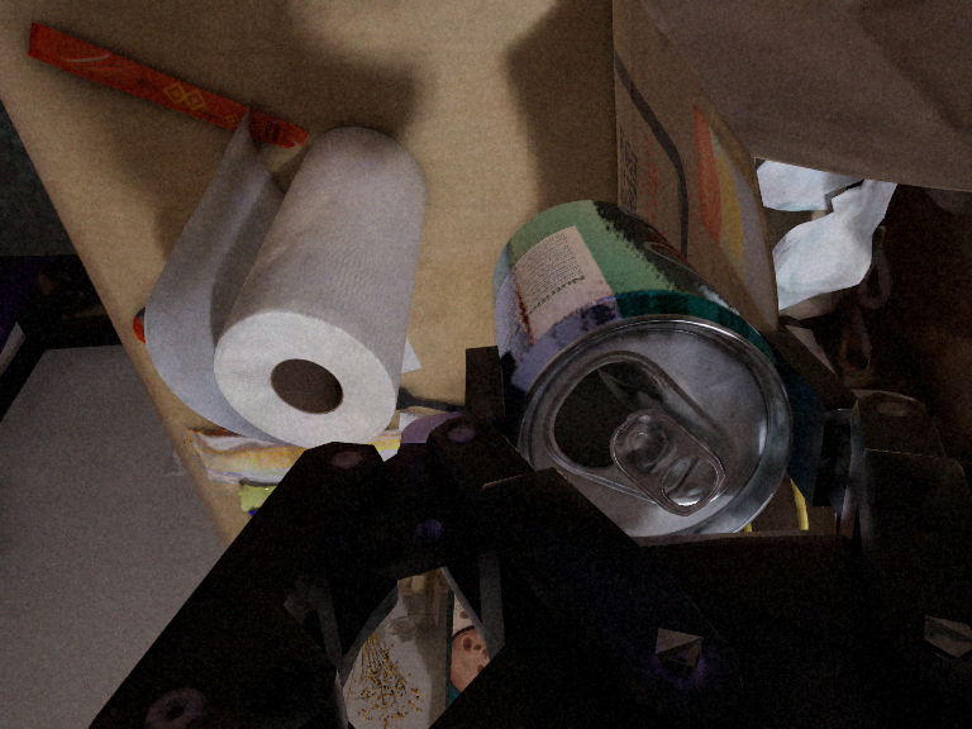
The side-to-side move that centers the gripper on the paper towel roll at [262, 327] is 6.2 inches left.
Ignoring sideways offset, the paper towel roll is ahead of the fingertips along the approach axis by 9.7 inches.
